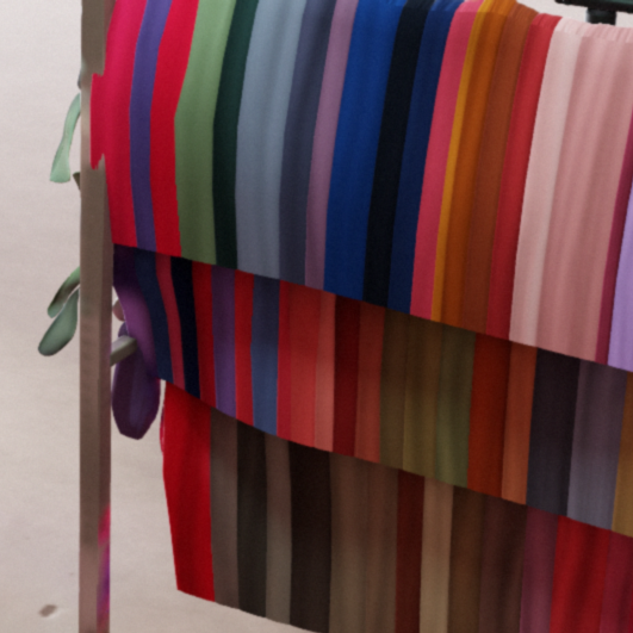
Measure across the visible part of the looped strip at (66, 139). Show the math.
Actual span ≈ 15.1 cm
Opposite edges: (58, 183), (76, 94)
Apparent span = √((76 - 58)² + (183 - 94)²) = 91 px
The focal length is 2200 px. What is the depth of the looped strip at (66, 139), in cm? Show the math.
Distance from the camera = focal length · actual span / apparent span = 2200 · 15.1 / 91 = 365.1 cm
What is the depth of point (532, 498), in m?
3.49
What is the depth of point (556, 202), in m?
3.21
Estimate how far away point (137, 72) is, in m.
3.44
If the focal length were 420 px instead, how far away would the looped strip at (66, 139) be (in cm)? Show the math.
Distance from the camera = focal length · actual span / apparent span = 420 · 15.1 / 91 = 69.7 cm
